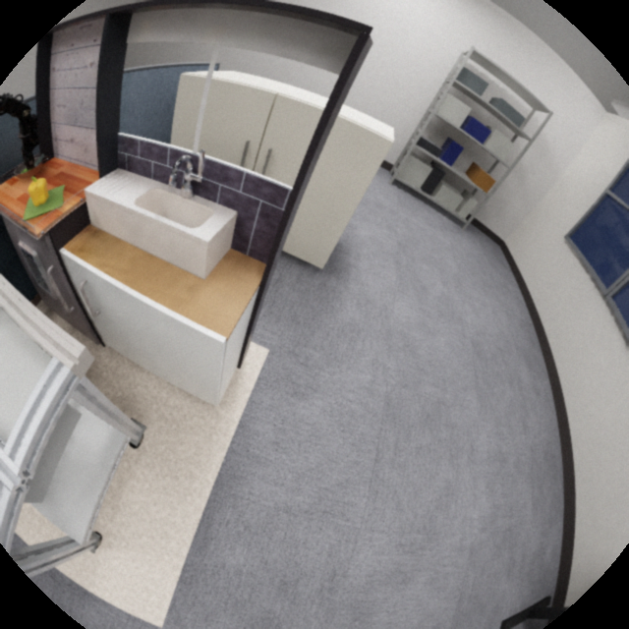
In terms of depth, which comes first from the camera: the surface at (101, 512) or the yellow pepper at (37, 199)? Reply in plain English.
The nearer to the camera, of the surface at (101, 512) and the yellow pepper at (37, 199), is the yellow pepper at (37, 199).
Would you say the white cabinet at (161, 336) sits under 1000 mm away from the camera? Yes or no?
yes
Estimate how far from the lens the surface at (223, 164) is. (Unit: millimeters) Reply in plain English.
The depth of the surface at (223, 164) is 423 mm.
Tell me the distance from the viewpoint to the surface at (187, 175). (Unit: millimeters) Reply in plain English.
The distance from the camera to the surface at (187, 175) is 431 mm.
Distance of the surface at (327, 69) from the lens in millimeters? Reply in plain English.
The depth of the surface at (327, 69) is 269 mm.
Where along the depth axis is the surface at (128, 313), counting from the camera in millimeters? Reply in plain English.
The camera depth at the surface at (128, 313) is 476 mm.
